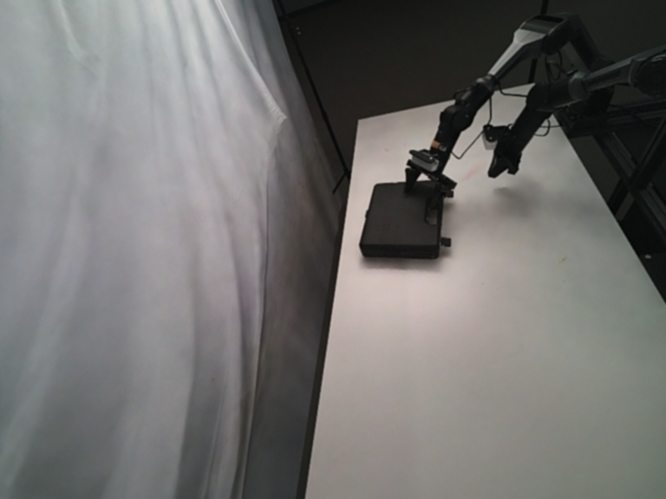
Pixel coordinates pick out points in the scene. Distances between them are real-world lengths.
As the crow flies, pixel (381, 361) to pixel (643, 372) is 0.465 m.
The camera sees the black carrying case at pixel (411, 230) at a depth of 0.850 m.
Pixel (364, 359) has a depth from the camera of 0.723 m.
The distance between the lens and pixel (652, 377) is 0.562 m.
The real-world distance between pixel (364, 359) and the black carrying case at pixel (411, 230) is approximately 0.358 m.
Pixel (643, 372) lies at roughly 0.569 m from the camera.
